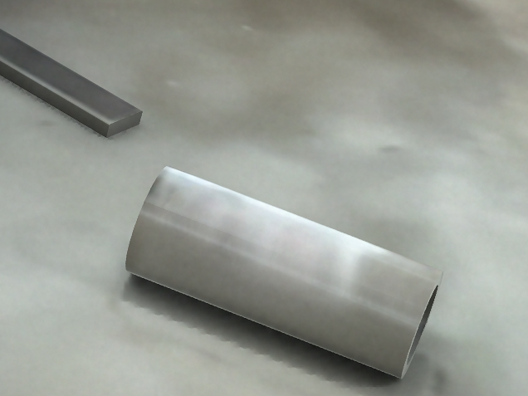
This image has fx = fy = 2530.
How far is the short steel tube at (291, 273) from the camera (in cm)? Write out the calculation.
Real size ≈ 8.4 cm
Endpoints: (138, 214), (425, 326)
Size in the image = sqrt((425 - 138)^2 + (326 - 214)^2) = 308 px
Distance = focal length * real size / size in the image = 2530 * 8.4 / 308 = 69.0 cm
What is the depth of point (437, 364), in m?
0.71
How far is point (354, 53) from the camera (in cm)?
87.5
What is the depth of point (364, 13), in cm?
90.6
